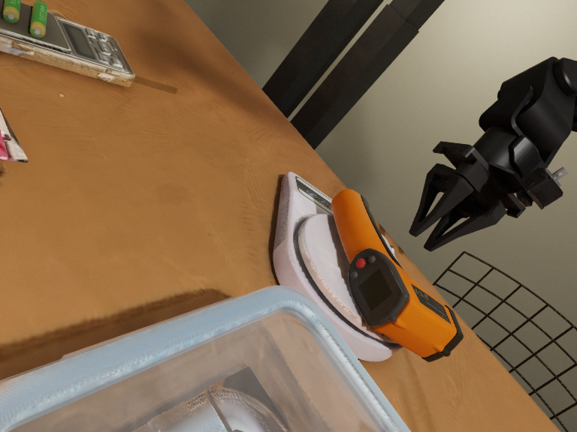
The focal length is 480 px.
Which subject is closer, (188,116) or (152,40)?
(188,116)

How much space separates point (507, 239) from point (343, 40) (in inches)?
68.49

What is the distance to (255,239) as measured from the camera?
1.300ft

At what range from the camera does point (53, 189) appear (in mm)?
293

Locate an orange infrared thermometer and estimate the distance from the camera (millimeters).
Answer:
(378, 298), 339 millimeters

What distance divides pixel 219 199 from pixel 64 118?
131mm

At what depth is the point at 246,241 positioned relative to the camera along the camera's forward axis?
0.39 m

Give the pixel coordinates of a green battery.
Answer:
(10, 13)

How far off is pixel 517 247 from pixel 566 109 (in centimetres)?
194.0

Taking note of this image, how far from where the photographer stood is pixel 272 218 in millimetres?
437

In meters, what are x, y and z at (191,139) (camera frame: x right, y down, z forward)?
(-0.089, -0.071, 0.443)

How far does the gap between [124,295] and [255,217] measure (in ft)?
0.55

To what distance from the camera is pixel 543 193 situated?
1.414 feet

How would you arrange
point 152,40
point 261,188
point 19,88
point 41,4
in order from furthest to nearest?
point 152,40 > point 261,188 > point 41,4 > point 19,88

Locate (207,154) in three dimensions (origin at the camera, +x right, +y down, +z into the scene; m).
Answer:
(-0.075, -0.057, 0.442)

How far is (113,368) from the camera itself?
16.5cm

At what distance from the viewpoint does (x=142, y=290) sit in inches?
11.14

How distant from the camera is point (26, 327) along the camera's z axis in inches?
8.82
